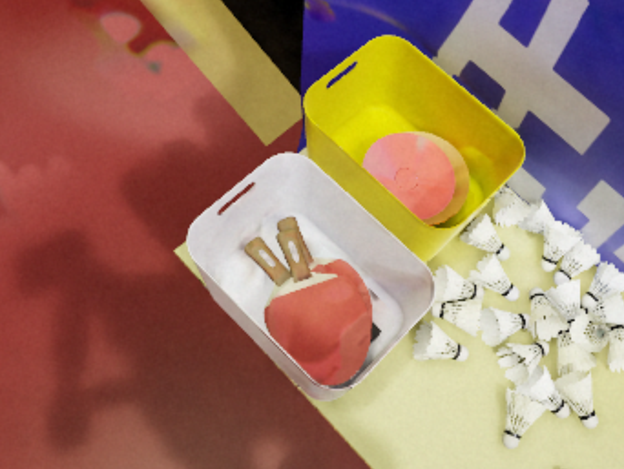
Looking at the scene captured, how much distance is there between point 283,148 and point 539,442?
124.7 centimetres

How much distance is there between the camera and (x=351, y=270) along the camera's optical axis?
111.7cm

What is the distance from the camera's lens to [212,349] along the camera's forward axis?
1.85 m

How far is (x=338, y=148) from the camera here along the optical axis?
104.8 cm

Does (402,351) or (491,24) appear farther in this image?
(402,351)

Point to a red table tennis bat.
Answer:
(336,351)

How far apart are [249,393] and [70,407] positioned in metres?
0.44

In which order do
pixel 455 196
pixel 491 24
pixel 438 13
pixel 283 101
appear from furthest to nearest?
1. pixel 283 101
2. pixel 455 196
3. pixel 438 13
4. pixel 491 24

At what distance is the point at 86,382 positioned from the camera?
5.932 ft

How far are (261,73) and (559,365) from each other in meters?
1.42

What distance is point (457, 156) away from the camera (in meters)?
1.21

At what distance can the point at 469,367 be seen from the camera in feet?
3.68

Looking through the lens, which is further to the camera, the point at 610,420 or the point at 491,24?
the point at 610,420

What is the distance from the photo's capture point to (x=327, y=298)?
106.8cm

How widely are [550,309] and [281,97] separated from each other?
128.1 cm

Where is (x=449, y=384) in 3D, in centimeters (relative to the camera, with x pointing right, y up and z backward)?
(22.3, -24.1, -111.0)

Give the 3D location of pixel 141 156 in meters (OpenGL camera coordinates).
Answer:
(-0.503, 0.234, -2.056)

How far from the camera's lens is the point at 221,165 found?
6.745 feet

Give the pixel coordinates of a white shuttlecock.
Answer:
(438, 340)
